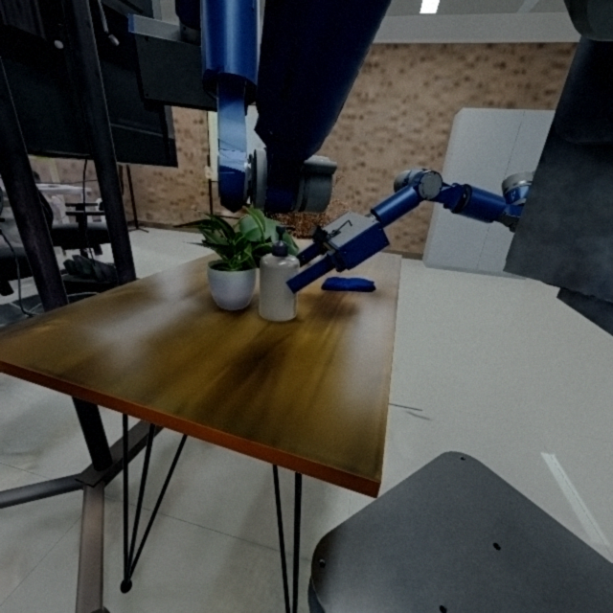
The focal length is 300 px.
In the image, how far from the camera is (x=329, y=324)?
577mm

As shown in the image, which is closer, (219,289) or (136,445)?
(219,289)

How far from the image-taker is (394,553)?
1.868ft

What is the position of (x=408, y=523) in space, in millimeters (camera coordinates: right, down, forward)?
(211, 448, 621)

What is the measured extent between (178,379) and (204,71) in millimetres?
353

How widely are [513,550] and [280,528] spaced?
46.3 cm

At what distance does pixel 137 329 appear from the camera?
1.674 ft

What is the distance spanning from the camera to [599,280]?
0.771ft

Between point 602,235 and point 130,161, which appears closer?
point 602,235

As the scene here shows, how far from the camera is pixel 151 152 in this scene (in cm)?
102.1

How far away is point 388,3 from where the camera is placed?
6.06 inches

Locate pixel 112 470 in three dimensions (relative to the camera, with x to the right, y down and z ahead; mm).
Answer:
(-607, 514, 940)

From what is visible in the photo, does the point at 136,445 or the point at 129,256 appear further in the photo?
the point at 136,445

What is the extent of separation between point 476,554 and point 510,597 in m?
0.069

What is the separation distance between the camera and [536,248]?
26.6 cm

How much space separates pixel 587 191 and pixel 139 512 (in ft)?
2.854

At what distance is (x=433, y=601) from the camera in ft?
1.661
